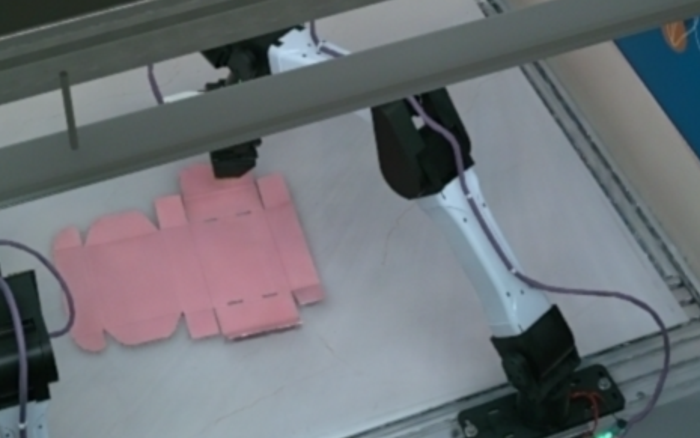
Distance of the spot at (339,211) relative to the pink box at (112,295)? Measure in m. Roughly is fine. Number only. 0.3
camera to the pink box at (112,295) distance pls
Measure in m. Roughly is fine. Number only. 2.3
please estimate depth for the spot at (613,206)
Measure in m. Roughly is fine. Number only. 2.4
